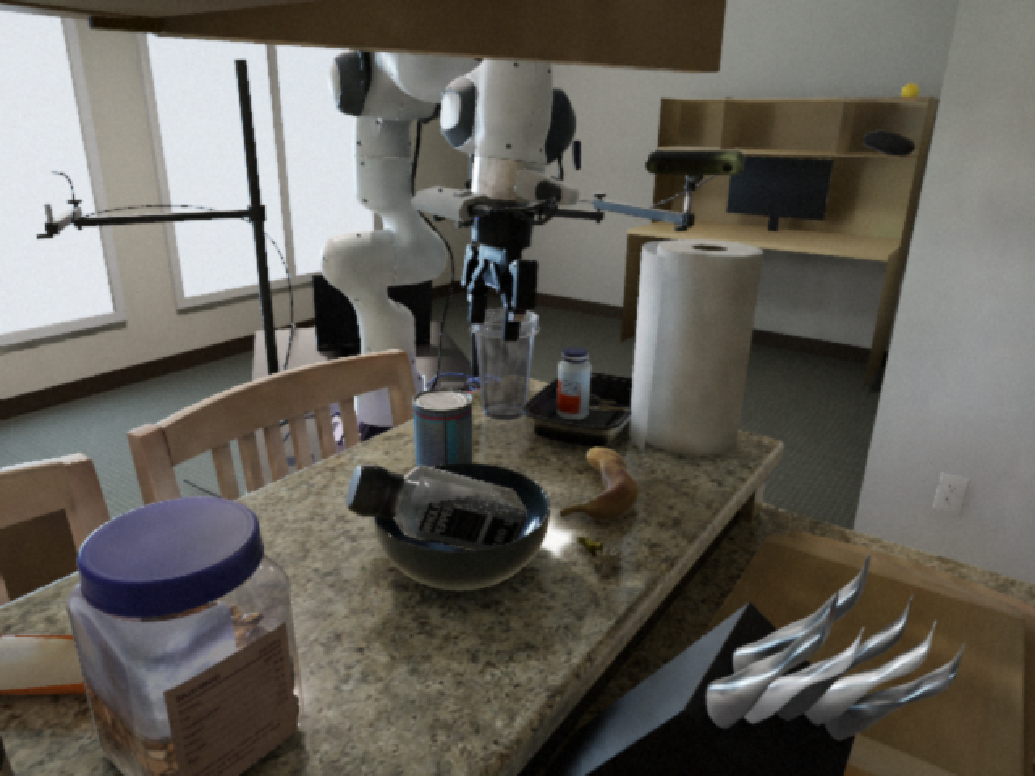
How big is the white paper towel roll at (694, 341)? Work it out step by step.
Physical size ≈ 30.2 cm
Opposite edges: (686, 455), (703, 239)
Size in pixels = √((703 − 686)² + (455 − 239)²) = 217 px
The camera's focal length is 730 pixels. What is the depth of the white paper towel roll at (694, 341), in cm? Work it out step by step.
Depth = focal length × physical size ÷ size in pixels = 730 × 30.2 ÷ 217 = 101.6 cm
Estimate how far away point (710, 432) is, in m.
1.016
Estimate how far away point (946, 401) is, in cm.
201.0
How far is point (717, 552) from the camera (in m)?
1.007
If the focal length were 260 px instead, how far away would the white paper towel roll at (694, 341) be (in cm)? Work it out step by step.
Depth = focal length × physical size ÷ size in pixels = 260 × 30.2 ÷ 217 = 36.2 cm
